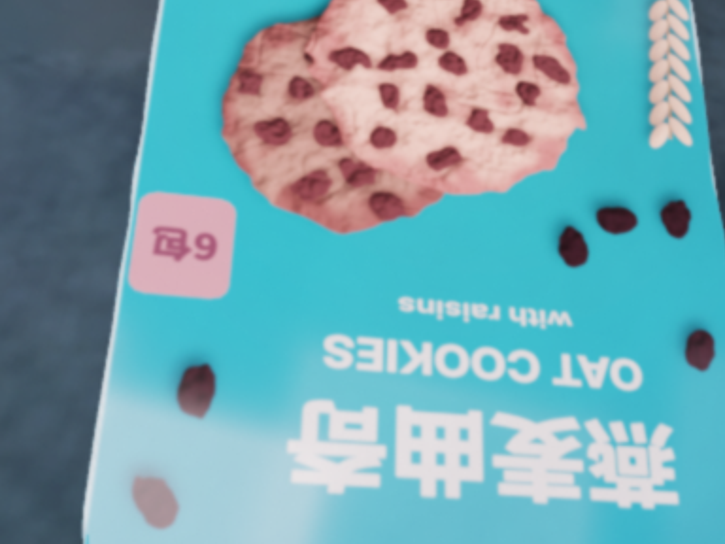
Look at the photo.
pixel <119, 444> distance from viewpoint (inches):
7
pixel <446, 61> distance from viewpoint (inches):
9
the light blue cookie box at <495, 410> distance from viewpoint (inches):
7
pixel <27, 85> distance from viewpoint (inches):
10
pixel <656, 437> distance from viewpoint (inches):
7
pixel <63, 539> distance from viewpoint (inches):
9
